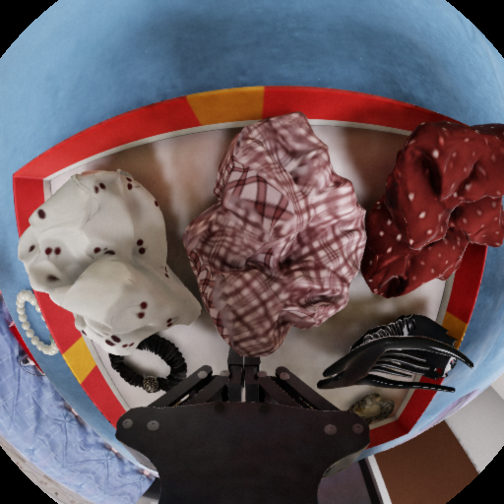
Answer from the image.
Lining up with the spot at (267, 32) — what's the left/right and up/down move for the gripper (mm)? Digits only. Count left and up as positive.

[-12, +183]

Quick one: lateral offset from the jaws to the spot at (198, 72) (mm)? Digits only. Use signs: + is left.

+25

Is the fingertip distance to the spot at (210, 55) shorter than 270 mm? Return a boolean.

true

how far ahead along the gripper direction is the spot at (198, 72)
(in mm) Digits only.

11

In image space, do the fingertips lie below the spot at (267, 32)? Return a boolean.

true

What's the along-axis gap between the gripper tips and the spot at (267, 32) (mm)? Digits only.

9

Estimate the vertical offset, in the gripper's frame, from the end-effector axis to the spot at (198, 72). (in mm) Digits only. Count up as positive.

+155

